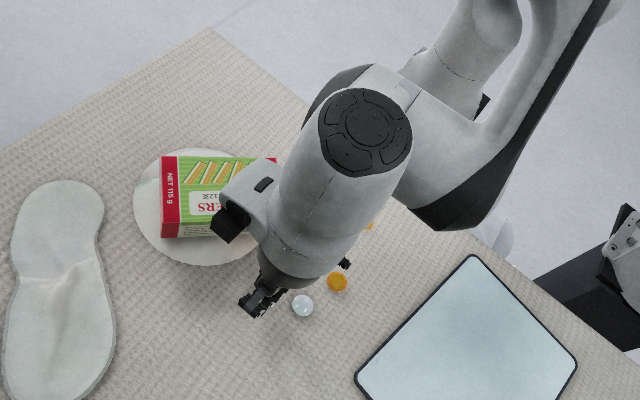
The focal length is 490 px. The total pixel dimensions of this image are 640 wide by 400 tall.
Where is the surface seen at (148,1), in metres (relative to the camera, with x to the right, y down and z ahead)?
(-0.644, -0.745, 1.835)

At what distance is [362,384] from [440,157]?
357 mm

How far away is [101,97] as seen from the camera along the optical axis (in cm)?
72.7

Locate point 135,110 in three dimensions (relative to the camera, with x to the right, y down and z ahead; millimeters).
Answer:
(-277, -134, 734)

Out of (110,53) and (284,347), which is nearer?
(284,347)

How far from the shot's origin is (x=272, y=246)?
0.44 meters

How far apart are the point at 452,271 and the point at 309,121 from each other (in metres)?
0.49

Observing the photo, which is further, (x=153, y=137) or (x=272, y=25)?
(x=272, y=25)

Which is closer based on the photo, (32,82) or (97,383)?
(97,383)

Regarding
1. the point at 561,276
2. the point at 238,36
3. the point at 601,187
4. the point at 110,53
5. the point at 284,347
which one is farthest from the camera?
the point at 601,187

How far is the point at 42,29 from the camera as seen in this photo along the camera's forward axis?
64.15 inches

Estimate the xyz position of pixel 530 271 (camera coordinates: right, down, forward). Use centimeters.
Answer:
(75.4, 25.6, 175.1)

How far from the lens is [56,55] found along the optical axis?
1.60m

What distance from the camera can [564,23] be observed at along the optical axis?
344 millimetres

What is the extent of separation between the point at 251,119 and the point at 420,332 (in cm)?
41.8

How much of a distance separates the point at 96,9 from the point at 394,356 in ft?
5.45

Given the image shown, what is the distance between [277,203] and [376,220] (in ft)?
1.23

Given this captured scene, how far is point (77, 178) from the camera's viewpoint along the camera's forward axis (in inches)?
25.77

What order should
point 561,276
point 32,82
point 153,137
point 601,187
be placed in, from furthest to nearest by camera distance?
1. point 601,187
2. point 32,82
3. point 561,276
4. point 153,137

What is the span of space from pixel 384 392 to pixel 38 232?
477 mm

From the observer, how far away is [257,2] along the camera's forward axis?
6.609 ft

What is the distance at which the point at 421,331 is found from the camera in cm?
69.1

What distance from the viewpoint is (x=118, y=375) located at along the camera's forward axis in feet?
1.82
